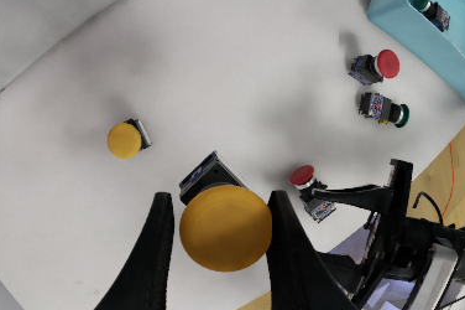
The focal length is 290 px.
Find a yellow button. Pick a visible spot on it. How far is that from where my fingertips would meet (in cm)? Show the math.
Where the fingertips would meet: pixel (222, 202), depth ≈ 11.7 cm
Yellow button: pixel (221, 199), depth ≈ 10.4 cm
Forward = object depth − fingertip depth = 10.4 − 11.7 = -1.3 cm
Right of the fingertips ≈ -0.1 cm
Down from the fingertips ≈ -0.5 cm
Total distance = √(forward² + right² + down²) = √((-1.3)² + (-0.1)² + (-0.5)²) = 1.4 cm
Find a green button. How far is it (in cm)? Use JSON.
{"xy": [375, 110], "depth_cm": 35.7}
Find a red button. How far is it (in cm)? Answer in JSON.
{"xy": [377, 70], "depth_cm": 31.8}
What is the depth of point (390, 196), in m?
0.214
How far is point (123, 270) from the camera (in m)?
0.081
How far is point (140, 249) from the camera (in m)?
0.088
